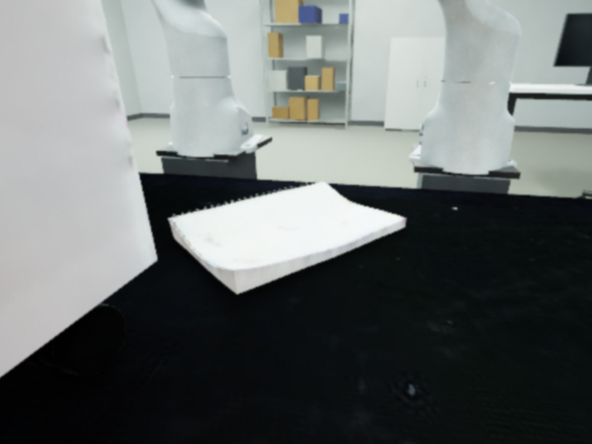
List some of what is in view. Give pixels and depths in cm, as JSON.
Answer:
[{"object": "white notebook", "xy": [276, 247], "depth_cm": 34.4}]

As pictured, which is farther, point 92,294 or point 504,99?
point 504,99

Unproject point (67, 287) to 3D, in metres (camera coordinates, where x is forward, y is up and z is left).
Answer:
(0.176, -0.031, 0.106)

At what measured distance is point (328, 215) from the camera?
0.418 m

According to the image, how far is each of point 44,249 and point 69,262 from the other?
0.56 inches

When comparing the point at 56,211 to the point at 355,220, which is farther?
the point at 355,220

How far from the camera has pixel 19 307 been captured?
0.512ft

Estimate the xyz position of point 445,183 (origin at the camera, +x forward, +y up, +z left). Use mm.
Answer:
(596, 66, -256)

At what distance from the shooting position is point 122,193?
0.204 m

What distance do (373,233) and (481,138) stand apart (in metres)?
0.333

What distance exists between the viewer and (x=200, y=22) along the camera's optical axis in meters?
0.649

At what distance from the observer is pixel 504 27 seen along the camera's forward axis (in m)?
0.508

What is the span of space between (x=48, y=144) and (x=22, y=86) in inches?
0.91

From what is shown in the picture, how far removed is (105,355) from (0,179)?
0.120 metres

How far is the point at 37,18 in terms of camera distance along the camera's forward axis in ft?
0.505

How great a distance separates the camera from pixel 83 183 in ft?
0.591

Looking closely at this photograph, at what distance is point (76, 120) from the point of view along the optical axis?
0.570 ft

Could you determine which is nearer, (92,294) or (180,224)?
(92,294)
